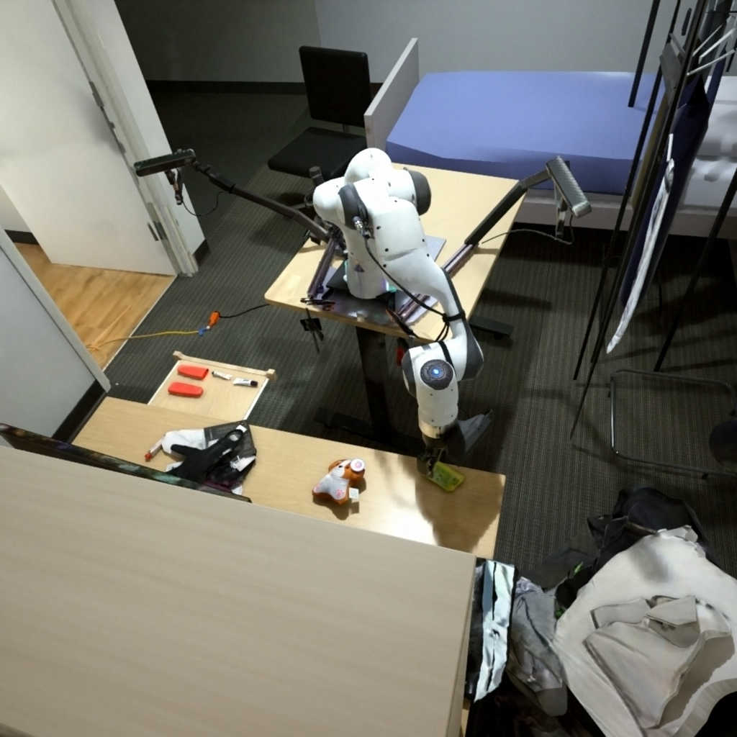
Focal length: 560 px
Q1. Does the surface at (x=653, y=342) sit beyond the 170cm mark from the camera?
A1. yes

Q2. How far is the hanging cloth near (x=628, y=308) from me, looking through this camera? Roughly is fine.
A2. about 160cm

Q3. How much distance separates the camera from the surface at (x=69, y=706)? Roughly is fine.
A3. about 48cm

Q4. Any idea how far the black glove near (x=206, y=457) is from the white cloth near (x=656, y=653)? Roughly is fine.
A4. about 126cm

